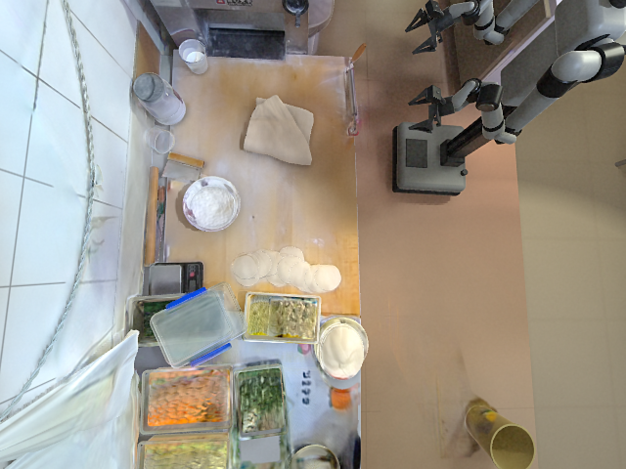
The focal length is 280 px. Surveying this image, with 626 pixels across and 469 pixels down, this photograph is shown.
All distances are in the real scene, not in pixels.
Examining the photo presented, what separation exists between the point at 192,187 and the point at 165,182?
19.7 centimetres

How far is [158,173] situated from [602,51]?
1572 millimetres

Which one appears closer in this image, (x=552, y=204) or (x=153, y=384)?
(x=153, y=384)

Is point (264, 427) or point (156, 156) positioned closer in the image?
point (264, 427)

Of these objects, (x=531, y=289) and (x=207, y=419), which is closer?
(x=207, y=419)

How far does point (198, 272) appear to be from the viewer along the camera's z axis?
3.734 feet

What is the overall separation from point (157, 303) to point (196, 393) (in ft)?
1.184

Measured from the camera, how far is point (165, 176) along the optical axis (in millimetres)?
1184

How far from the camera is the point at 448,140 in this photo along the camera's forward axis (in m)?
1.845

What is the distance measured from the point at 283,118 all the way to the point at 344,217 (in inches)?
19.77

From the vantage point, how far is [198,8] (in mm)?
1081

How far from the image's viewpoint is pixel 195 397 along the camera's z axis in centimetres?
101.2

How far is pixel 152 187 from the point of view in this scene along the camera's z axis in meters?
1.179

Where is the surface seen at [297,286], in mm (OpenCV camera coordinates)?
(-63, 218, 1170)

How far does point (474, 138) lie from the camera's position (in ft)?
5.147

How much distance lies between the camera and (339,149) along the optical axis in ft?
4.111

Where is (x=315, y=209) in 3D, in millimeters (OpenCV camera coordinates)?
(11, -108, 1215)
